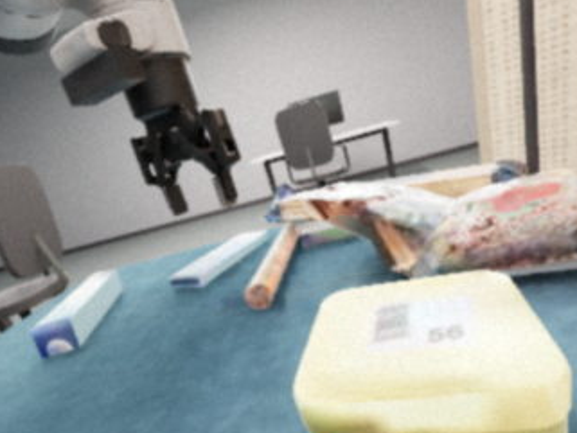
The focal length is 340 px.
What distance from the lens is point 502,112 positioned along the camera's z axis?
35.22 inches

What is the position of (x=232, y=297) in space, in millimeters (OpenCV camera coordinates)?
(-54, 84, 336)

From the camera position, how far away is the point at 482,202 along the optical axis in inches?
9.86

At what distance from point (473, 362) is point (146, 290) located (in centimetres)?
42.2

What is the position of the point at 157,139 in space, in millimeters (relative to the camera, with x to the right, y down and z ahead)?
(-147, -82, 416)

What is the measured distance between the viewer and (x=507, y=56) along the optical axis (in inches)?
33.66

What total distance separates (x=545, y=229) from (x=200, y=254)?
0.449m

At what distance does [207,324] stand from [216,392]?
0.324 ft

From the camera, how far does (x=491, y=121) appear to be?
0.919 m

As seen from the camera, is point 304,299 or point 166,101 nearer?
point 304,299

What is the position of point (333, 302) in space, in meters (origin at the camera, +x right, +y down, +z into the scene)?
(0.020, 0.040, 0.147)

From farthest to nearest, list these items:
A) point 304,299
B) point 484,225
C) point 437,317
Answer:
point 304,299, point 484,225, point 437,317

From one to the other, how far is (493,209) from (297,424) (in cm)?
19.4

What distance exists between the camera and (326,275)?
12.69 inches

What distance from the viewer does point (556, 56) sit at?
78.5cm

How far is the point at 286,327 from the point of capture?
25.0 cm

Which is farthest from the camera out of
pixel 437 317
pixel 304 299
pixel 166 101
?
pixel 166 101

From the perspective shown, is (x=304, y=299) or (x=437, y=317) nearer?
(x=437, y=317)

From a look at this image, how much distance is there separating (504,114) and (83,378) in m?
1.029

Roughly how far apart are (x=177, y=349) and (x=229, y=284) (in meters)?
0.114

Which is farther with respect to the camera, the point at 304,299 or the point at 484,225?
the point at 304,299

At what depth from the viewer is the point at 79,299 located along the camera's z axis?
37.1 cm

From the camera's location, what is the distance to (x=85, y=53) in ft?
1.094
